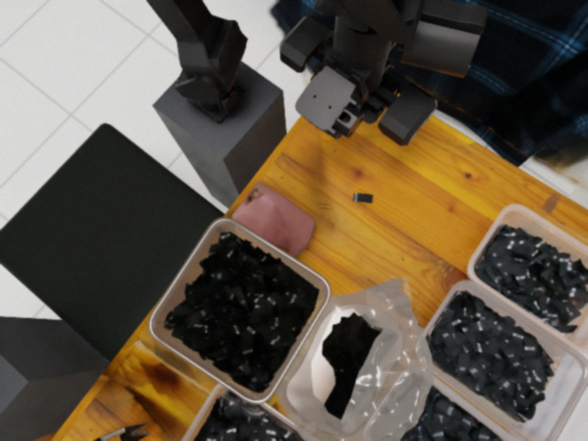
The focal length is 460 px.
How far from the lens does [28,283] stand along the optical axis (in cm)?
83.0

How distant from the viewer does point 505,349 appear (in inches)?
22.47

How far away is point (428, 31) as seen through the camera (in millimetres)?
398

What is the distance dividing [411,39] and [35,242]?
76.2cm

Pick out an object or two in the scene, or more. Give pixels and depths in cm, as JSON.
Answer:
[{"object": "clear tub", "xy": [187, 276], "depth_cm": 56.9}]

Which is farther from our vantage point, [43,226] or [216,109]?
[43,226]

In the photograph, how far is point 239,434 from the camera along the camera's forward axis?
55.7cm

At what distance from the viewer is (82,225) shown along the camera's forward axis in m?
0.853

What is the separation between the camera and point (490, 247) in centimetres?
61.0

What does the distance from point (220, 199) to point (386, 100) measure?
0.653 metres

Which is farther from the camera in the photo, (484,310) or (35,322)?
(35,322)

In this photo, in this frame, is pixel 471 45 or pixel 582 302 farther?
pixel 582 302

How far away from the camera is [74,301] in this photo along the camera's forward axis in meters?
0.820

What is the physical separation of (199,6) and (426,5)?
0.250 meters

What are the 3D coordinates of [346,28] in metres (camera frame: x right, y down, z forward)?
(0.047, -0.171, 0.412)

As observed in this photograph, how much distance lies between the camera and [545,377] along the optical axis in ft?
1.879

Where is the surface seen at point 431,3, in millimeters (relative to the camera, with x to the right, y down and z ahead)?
(116, -184, 390)

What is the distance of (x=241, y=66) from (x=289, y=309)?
378mm
